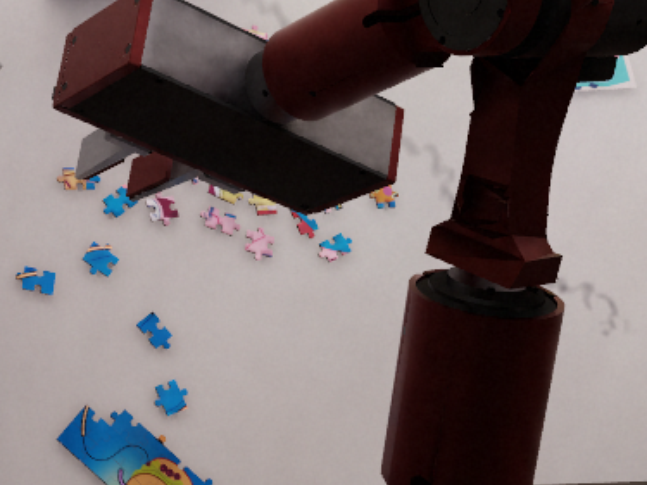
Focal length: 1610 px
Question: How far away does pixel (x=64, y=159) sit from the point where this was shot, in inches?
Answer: 40.9in

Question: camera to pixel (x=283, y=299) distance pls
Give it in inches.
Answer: 42.5in

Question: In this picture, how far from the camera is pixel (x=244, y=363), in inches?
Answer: 41.3in

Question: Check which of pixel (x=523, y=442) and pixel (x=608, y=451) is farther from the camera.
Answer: pixel (x=608, y=451)

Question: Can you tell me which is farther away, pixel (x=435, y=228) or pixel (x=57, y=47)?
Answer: pixel (x=57, y=47)

